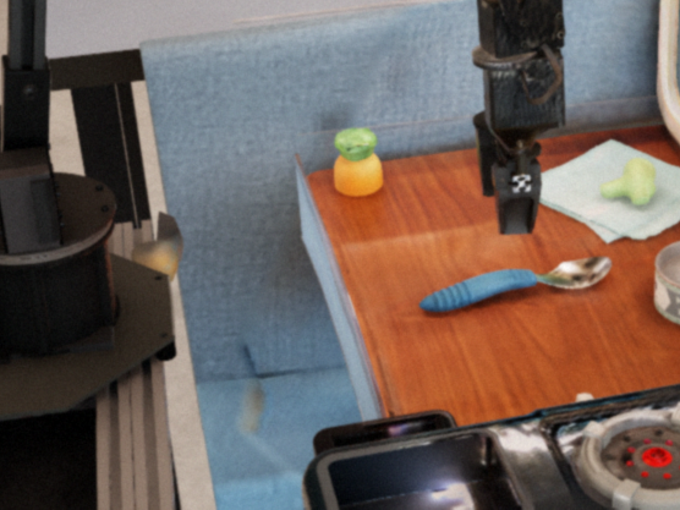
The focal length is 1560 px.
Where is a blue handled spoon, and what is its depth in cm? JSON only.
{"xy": [466, 292], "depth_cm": 104.0}
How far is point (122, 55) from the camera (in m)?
1.360
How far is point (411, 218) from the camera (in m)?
1.151
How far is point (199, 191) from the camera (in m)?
1.237
